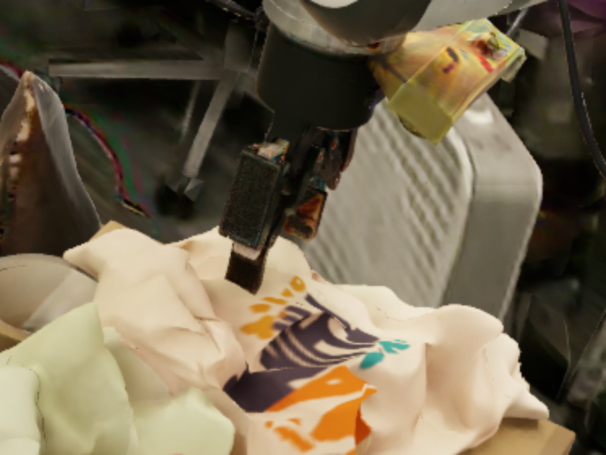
Need the closer of point (493, 223) and point (319, 137) to the camera. point (319, 137)
What distance separates point (244, 423) from the camera? 1.12 metres
whats closer to the camera point (82, 264) or point (26, 116) point (82, 264)
What depth does the camera see point (34, 390) at? 1.06 metres
Could you check if point (426, 450) is closer to the camera than 1.7 metres? (yes/no) yes
How much is the distance from point (26, 116) to point (34, 390)? 0.69 metres
how far away is point (244, 423) from point (82, 264) 0.17 metres
